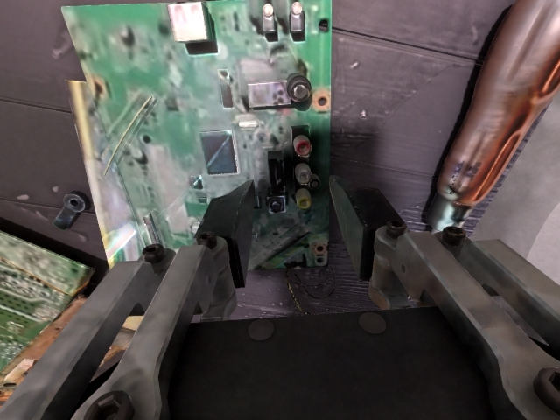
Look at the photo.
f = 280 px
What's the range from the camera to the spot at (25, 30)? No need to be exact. I'd estimate 0.13 m.
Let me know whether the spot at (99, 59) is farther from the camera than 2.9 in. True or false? true
